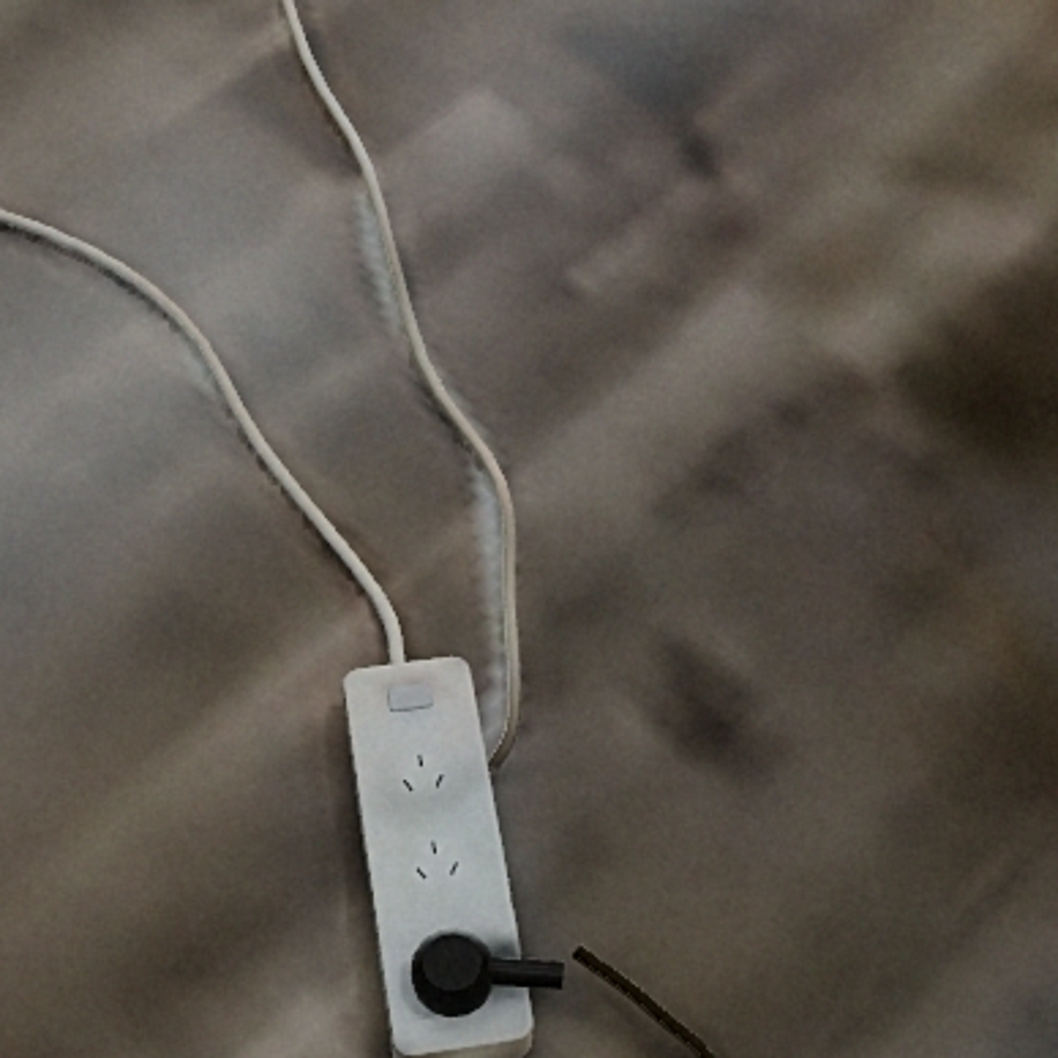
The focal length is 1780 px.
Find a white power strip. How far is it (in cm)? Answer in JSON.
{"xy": [424, 792], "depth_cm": 77.8}
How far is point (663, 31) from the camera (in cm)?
106.0
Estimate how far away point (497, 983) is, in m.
0.724
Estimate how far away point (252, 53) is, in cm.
104.1
